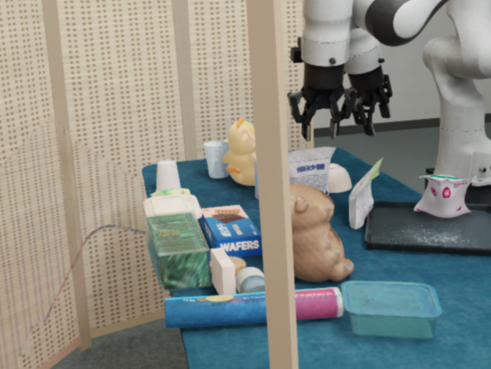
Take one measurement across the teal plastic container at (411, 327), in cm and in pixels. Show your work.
Actual span ≈ 12.3 cm
Edge pixels: (351, 325), (434, 330)
Apparent span = sqrt((434 - 351)^2 + (330 - 325)^2) = 83 px
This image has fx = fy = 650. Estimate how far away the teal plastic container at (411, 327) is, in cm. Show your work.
Distance from the camera = focal length * actual span / apparent span = 650 * 12.3 / 83 = 96.3 cm
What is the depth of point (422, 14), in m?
1.10
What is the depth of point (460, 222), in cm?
146.5
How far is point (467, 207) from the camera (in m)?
1.53
